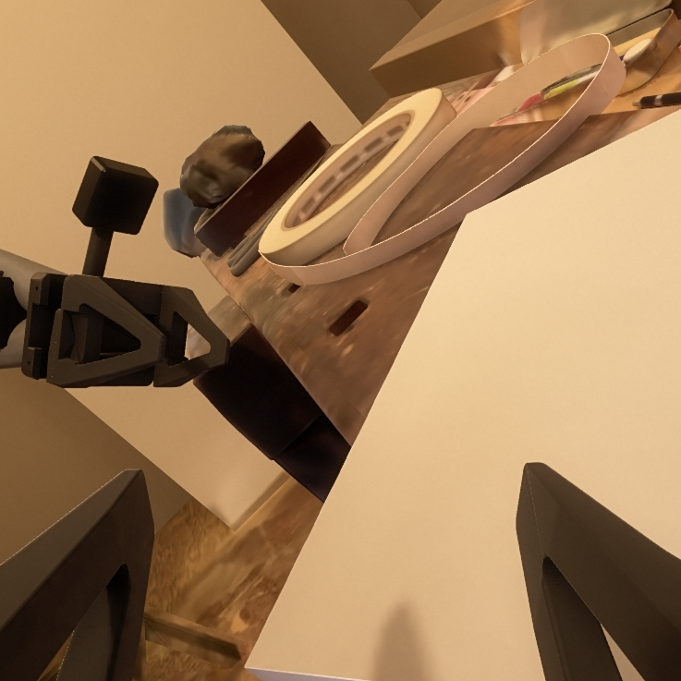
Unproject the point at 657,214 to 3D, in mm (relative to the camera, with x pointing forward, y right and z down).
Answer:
(256, 111, -44)

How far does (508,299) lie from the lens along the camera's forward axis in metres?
0.286

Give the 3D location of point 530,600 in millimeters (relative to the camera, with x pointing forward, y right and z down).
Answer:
(112, 29, 40)

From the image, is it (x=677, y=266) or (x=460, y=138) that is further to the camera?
(x=460, y=138)

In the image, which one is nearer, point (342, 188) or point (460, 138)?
point (460, 138)

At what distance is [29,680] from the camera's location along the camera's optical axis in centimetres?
7.4

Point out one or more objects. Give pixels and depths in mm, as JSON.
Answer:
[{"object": "black pen", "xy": [664, 100], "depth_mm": 490}, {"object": "dark brown block", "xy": [298, 148], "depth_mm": 920}]

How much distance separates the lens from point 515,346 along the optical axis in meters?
0.258

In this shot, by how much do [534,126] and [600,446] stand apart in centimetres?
32.2

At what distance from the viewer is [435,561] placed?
20.6 cm

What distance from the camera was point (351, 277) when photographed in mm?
499

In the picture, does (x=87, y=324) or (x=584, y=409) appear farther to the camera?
(x=87, y=324)

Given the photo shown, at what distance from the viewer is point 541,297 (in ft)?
0.886

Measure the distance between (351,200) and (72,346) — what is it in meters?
0.238

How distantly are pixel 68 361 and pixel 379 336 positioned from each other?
7.19 inches

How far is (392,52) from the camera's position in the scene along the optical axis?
1.183m

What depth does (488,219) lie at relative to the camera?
358mm

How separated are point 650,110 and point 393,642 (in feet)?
0.971
